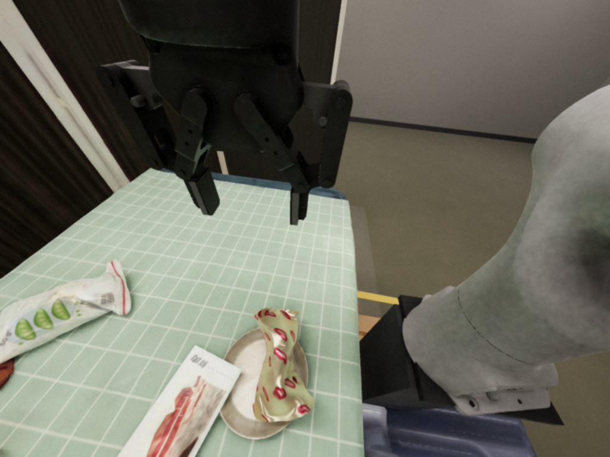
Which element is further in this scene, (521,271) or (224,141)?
(521,271)

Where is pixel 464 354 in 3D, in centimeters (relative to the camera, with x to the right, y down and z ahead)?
(21.5, 17.0, 26.4)

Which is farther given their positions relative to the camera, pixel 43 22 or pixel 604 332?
pixel 43 22

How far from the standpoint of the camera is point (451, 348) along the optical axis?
0.278 m

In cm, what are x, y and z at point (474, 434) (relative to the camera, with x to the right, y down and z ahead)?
(46.5, 56.5, 53.9)

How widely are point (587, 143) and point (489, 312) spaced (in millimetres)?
178

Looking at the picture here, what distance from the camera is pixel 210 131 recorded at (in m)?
0.121

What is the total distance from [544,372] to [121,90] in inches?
20.49

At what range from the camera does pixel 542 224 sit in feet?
0.608

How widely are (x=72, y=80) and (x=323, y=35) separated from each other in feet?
2.569

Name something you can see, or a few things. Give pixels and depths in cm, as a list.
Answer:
- white snack bag [55, 319]: 31.6 cm
- white picture card [210, 384]: 29.1 cm
- gold packet [291, 393]: 26.2 cm

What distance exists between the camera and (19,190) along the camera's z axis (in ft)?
1.880

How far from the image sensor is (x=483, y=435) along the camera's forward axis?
1.764 feet

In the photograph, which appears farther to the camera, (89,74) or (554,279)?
(89,74)

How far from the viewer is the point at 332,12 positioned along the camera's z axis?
2.235 feet

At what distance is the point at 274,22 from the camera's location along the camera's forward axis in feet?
0.253

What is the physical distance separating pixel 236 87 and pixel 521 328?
0.327 metres

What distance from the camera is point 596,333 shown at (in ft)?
0.552
